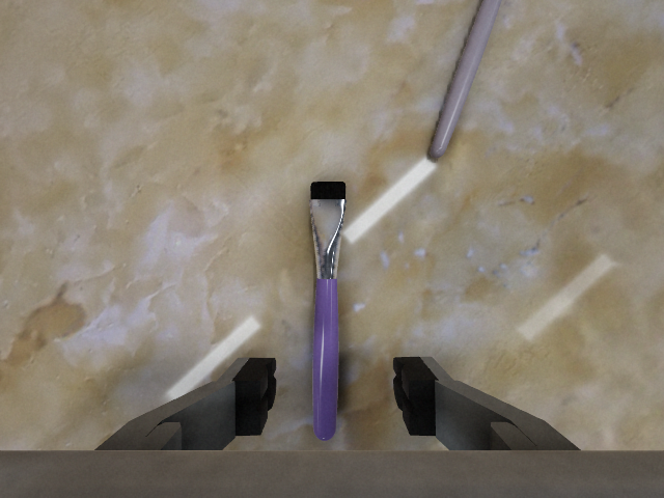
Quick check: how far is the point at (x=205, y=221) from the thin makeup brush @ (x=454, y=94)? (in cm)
16.1
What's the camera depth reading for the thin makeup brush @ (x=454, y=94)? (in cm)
11.0
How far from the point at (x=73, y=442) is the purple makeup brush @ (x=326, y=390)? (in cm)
16.1
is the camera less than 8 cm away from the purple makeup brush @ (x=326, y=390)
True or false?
False
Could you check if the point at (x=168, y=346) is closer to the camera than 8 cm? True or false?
False
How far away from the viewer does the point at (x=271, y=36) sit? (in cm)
12.0
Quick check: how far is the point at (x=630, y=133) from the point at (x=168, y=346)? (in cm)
30.4
